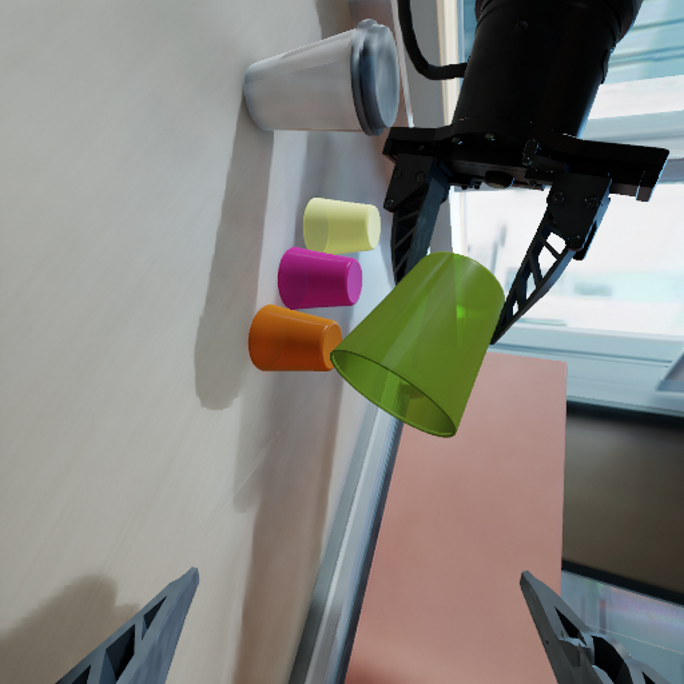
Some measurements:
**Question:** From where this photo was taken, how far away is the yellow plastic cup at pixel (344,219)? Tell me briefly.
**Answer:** Roughly 46.9 centimeters.

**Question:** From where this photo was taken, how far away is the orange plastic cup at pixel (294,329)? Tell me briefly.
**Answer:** Roughly 39.7 centimeters.

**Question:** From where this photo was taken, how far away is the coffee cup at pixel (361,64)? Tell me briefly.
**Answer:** Roughly 30.2 centimeters.

